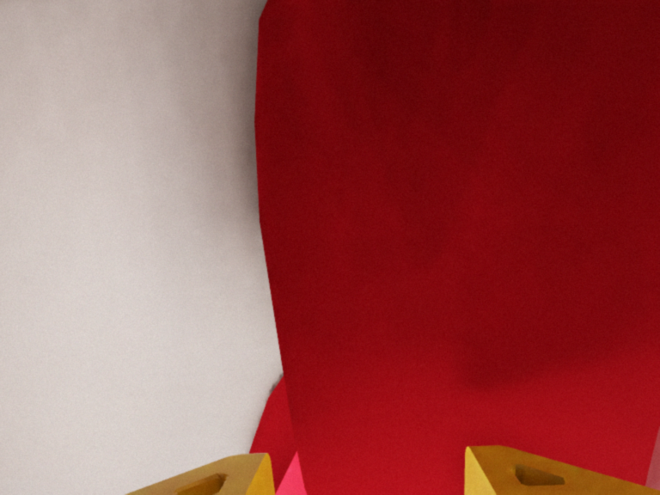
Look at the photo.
Q1. Point (178,263) is how far from the camera? Measure in mm.
A1. Approximately 136 mm.

Q2. Determine whether point (161,493) is located at a distance greater than 200 mm from the camera.
A2. No

Q3. quick q: point (126,259) farther from cam than point (269,244)?
A3. Yes

Q4. I'd like the distance from the camera to point (450,187). Measure in mm.
A4. Roughly 93 mm from the viewpoint.

